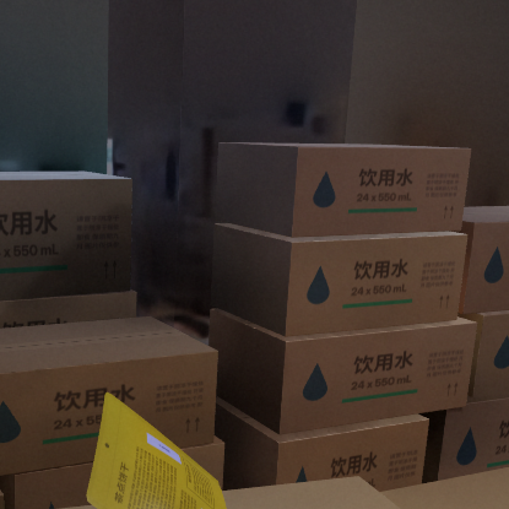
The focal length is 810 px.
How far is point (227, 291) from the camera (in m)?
2.049
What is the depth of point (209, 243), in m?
2.573
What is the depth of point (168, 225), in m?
2.568
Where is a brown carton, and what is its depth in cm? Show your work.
Location: (420, 189)
Endpoints: (216, 189), (466, 192)
Apparent span = √((466 − 216)² + (192 − 189)²) = 250 px
Actual span ≈ 59.7 cm
Depth = focal length × actual span / apparent span = 810 × 59.7 / 250 = 193.4 cm
